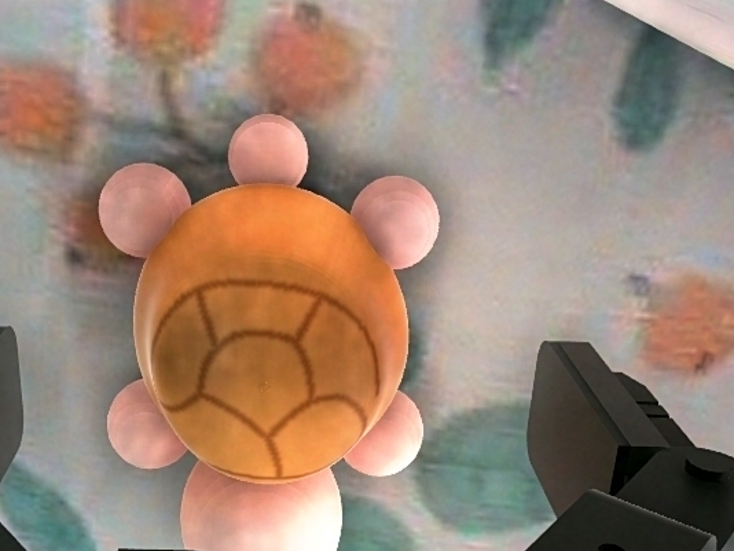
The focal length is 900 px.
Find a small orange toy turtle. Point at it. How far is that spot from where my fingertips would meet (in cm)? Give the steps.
Where the fingertips would meet: at (278, 371), depth: about 15.6 cm
Small orange toy turtle: at (260, 340), depth: about 13.7 cm
Ahead = object depth - fingertip depth = 13.7 - 15.6 = -1.9 cm
Right of the fingertips: about -0.2 cm
Down from the fingertips: about -0.6 cm
Distance = sqrt(ahead^2 + right^2 + down^2) = sqrt((-1.9)^2 + (-0.2)^2 + (-0.6)^2) = 2.0 cm
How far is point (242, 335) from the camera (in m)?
0.137
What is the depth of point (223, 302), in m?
0.137
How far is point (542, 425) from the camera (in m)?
0.145
